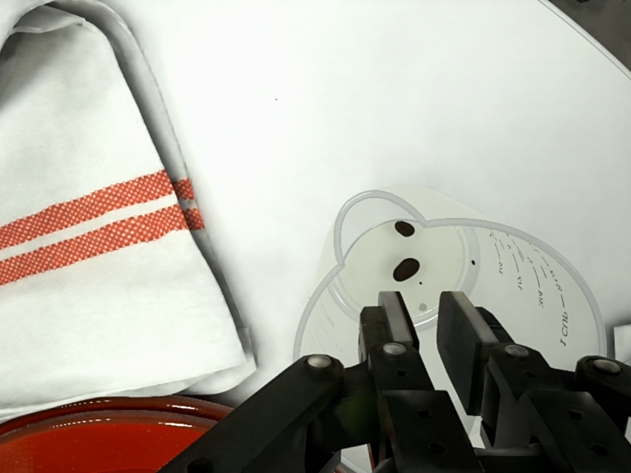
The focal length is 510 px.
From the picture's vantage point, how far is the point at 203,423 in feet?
0.68

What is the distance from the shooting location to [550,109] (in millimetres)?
202

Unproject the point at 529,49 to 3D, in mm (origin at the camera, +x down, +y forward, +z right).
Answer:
(-71, 195, 81)

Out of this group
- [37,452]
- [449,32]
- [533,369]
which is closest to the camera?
[533,369]

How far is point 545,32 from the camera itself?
0.19 meters

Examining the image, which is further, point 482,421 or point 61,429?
point 61,429

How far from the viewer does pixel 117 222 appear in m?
0.20

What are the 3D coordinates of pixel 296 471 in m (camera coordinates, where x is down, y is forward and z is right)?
(0.048, 0.105, -0.004)

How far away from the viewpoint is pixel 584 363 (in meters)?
0.12

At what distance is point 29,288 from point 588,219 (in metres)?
0.23

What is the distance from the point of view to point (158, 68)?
0.20 metres

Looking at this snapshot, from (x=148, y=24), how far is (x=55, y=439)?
17.0 cm

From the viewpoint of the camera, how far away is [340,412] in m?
0.12

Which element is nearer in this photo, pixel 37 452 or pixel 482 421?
pixel 482 421

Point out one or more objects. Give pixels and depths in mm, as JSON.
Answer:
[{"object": "coffee bean", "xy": [402, 271], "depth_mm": 215}]

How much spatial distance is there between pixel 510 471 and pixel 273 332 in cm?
15.3

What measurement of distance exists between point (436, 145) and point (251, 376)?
0.13 m

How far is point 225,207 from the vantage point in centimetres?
21.5
